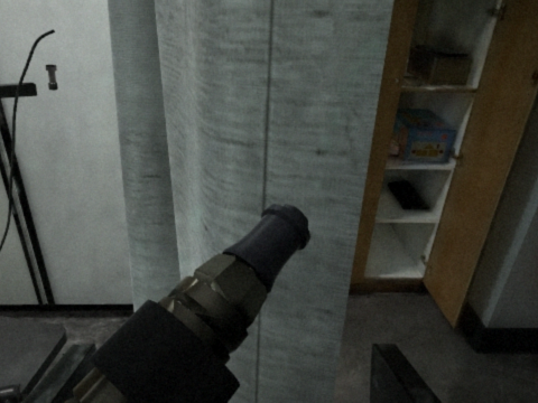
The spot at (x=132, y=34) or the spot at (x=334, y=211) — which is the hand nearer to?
The spot at (x=334, y=211)
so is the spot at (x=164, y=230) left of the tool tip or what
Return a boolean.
True
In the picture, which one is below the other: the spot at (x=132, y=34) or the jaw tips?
The jaw tips
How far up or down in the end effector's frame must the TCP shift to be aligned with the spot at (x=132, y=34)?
15.4 centimetres up
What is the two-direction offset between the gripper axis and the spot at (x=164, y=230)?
6.9 centimetres to the left, then 1.4 centimetres down
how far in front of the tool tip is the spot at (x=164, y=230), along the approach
Approximately 25.9 centimetres
